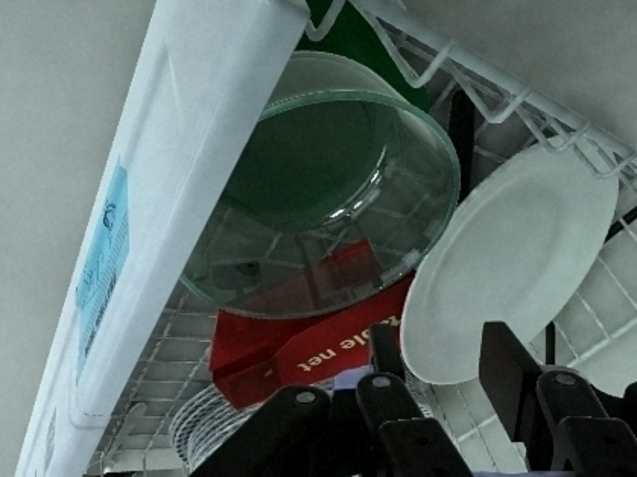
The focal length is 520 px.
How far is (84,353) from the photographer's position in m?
0.239

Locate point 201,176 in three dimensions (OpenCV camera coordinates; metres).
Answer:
(-0.034, -0.016, 0.161)

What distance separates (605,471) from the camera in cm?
8.0

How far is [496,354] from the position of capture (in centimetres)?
14.8

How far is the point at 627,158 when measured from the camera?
264mm

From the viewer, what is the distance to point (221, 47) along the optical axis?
14.4 centimetres

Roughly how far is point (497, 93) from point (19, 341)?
38.1cm

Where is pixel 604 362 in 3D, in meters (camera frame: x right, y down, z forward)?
(0.282, 0.126, 0.484)

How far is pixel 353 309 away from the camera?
354mm

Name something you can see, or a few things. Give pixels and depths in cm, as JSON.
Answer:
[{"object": "white wire dish rack", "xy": [224, 25], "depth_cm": 14.5}]

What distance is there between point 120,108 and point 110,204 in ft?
0.234

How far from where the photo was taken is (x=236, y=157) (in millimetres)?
159

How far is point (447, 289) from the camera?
1.300 feet
